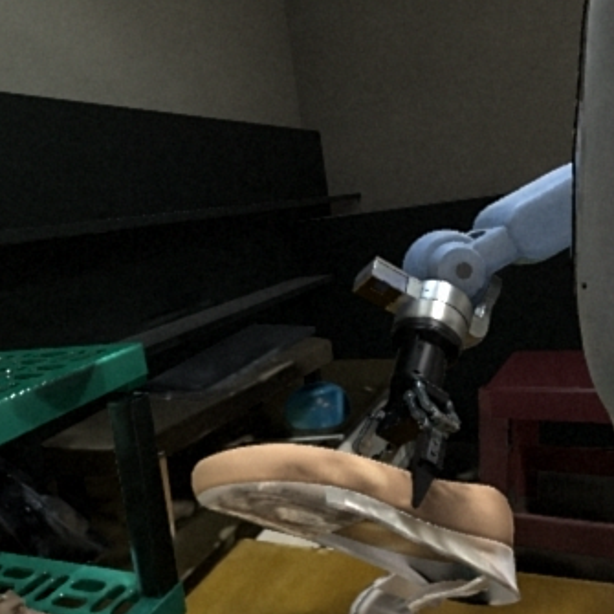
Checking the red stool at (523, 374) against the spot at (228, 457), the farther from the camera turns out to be the red stool at (523, 374).
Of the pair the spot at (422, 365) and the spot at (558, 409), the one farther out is the spot at (558, 409).
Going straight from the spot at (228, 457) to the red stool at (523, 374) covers 1.264 m.
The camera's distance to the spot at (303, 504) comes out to 0.466 m.
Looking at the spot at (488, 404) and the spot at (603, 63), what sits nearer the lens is the spot at (603, 63).
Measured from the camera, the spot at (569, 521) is 1.462 m away.
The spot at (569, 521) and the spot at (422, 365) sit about 1.060 m from each other.
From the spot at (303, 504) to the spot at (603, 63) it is 0.348 m.
